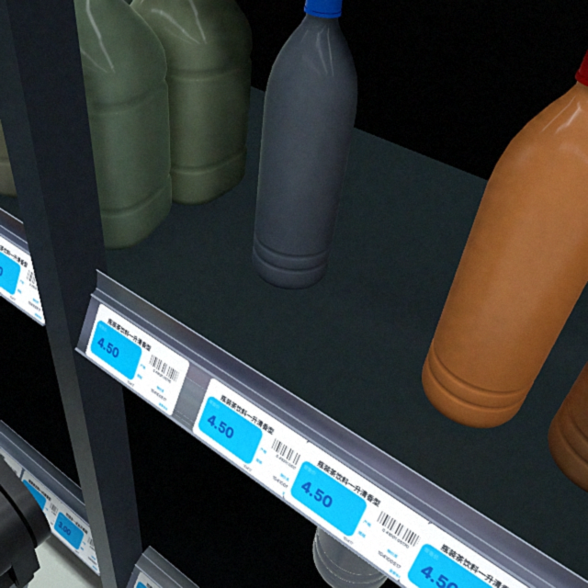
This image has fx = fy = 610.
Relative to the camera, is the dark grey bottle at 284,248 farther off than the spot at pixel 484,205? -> yes
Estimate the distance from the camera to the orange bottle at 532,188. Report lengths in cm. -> roughly 26.6 centimeters
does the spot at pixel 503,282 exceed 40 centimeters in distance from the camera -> no
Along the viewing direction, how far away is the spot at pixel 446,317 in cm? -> roughly 33.7 centimeters
